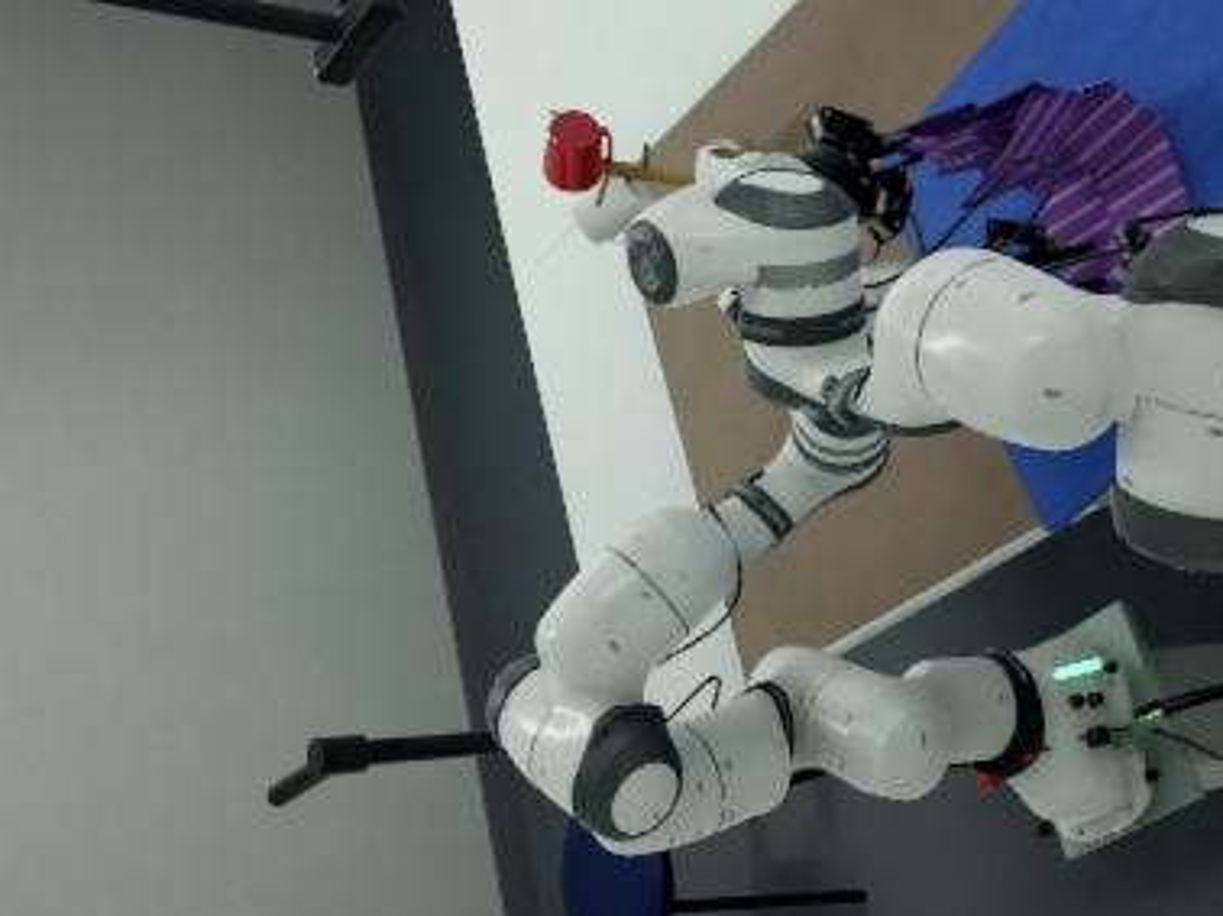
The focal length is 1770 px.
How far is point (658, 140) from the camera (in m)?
2.55
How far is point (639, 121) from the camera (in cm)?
259.9
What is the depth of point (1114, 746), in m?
1.94
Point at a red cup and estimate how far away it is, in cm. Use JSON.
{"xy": [571, 153], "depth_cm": 218.7}
